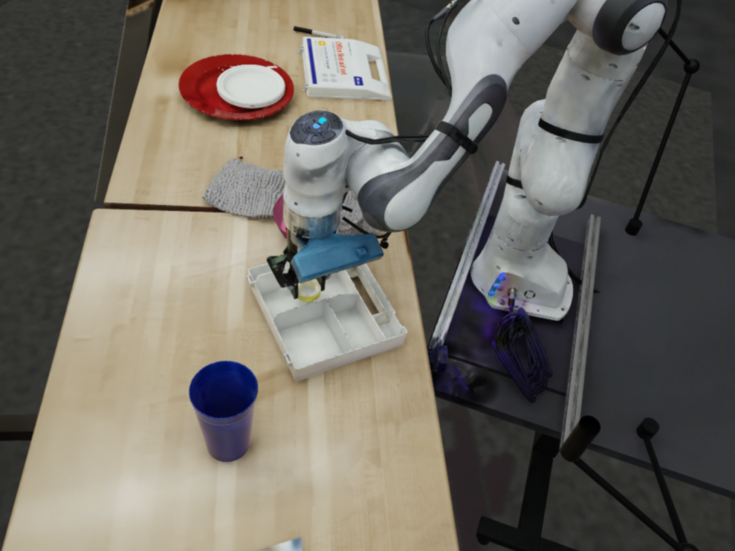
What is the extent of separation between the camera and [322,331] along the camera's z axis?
1.153 metres

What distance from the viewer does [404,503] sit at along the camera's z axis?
0.972 meters

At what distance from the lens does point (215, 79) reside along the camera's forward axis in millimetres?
1599

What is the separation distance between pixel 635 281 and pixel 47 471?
48.84 inches

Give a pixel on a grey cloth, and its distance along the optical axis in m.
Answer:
(250,197), 1.326 m

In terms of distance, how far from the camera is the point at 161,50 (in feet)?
5.438

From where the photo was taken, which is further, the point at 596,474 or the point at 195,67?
the point at 195,67

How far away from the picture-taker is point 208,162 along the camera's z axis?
4.623ft

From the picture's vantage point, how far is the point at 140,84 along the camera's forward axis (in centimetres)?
155.8

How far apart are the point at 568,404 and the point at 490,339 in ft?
0.660

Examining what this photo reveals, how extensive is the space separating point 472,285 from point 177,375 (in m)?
0.662

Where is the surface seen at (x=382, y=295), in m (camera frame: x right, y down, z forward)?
(0.026, 0.035, 1.178)

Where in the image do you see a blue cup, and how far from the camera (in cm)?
(224, 422), 87.2 cm

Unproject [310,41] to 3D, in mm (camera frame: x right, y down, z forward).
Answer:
(-146, -596, 1715)

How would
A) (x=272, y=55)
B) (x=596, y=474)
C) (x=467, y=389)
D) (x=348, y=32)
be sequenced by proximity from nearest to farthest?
(x=596, y=474), (x=467, y=389), (x=272, y=55), (x=348, y=32)

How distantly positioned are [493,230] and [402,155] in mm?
456

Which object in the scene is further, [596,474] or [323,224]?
[323,224]

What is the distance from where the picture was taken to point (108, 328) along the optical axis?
3.650ft

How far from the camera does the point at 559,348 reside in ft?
4.461

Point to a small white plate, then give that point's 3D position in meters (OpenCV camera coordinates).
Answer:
(258,80), at (-0.256, -0.460, 1.591)
